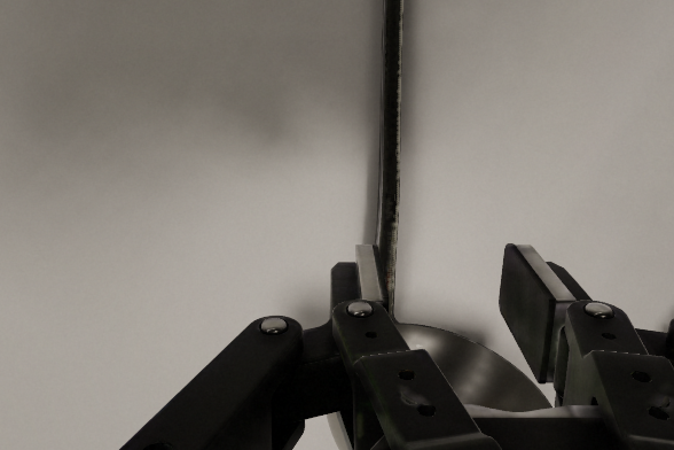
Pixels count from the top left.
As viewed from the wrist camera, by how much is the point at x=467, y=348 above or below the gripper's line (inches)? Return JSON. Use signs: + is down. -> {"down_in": 2.7}
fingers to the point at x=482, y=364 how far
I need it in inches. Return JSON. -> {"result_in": 4.1}
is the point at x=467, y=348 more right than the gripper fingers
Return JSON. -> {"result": true}
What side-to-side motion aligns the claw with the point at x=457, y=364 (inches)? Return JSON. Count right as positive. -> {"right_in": 1.0}
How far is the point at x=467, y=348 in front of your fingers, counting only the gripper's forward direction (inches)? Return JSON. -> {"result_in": 2.7}
